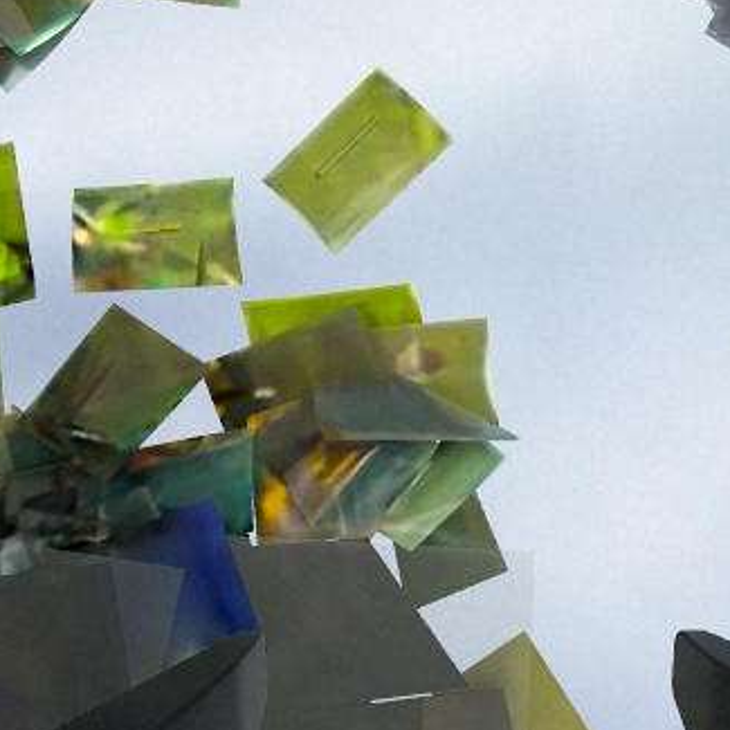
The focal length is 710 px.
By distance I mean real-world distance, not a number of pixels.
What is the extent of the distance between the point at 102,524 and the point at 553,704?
0.368ft

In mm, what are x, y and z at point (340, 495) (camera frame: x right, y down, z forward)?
(-5, 32, 168)

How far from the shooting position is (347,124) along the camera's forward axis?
0.612 ft

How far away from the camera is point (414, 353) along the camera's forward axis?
0.172m

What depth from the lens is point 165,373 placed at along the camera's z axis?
0.171 m

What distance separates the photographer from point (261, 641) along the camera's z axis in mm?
101

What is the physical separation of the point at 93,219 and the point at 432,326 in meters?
0.092

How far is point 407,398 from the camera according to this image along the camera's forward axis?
0.168 meters

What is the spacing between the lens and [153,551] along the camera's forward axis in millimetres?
165

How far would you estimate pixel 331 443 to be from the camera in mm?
170

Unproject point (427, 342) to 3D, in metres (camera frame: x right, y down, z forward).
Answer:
(0.016, -0.004, 0.171)

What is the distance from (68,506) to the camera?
0.175m
